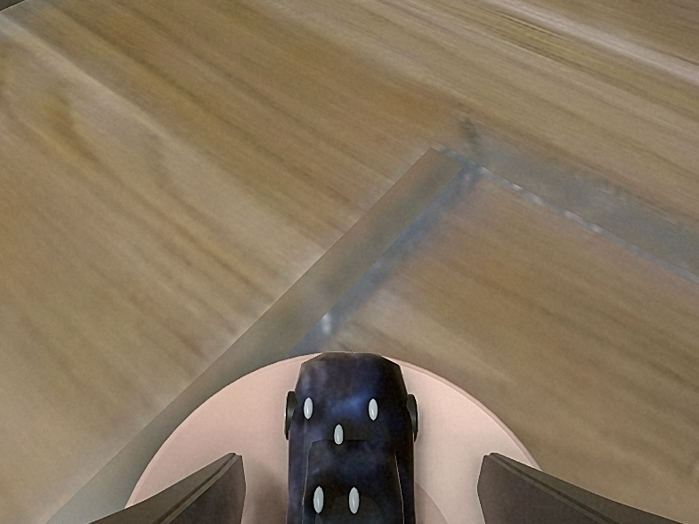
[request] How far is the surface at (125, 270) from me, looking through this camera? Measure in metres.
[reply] 0.160 m
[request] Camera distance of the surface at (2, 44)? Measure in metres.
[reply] 0.225 m
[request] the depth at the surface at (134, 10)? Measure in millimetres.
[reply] 244 mm
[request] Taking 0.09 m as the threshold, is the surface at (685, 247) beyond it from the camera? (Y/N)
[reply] Y
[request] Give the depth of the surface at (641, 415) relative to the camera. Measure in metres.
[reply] 0.141 m
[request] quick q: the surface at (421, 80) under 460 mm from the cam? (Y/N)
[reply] Y
